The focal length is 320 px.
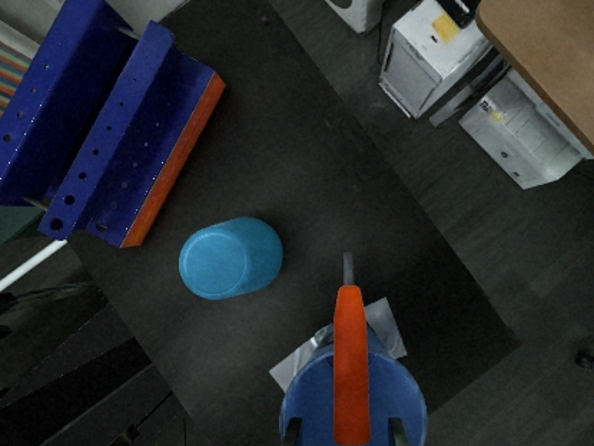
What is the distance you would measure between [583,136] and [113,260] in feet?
2.47

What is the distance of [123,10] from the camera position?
1.28 metres

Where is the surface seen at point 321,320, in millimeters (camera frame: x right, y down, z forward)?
(30, 100, 335)

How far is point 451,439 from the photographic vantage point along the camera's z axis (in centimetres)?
121.0

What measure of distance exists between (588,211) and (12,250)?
2.33m

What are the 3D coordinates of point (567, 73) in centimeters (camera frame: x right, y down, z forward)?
(49.9, -27.3, 51.5)

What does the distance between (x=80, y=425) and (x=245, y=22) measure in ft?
4.18

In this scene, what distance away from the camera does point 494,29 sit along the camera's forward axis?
537 mm

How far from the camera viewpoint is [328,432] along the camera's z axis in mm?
243

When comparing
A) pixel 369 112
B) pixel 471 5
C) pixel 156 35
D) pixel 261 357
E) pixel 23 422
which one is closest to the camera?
pixel 156 35

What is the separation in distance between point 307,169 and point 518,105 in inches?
40.99

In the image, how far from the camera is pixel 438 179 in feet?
4.05

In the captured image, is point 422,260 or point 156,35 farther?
point 422,260

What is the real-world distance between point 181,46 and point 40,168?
0.18 meters

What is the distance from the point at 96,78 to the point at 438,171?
1.19 m

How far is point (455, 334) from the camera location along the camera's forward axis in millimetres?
312

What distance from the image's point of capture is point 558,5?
51.9cm

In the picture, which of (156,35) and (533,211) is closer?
(156,35)

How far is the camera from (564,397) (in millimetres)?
1140

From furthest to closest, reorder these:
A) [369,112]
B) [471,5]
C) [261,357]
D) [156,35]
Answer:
[369,112] > [471,5] > [261,357] > [156,35]

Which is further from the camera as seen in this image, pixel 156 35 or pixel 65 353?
pixel 65 353

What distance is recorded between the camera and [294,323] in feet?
1.11

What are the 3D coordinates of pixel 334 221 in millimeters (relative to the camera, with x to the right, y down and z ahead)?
(43, -2, 335)
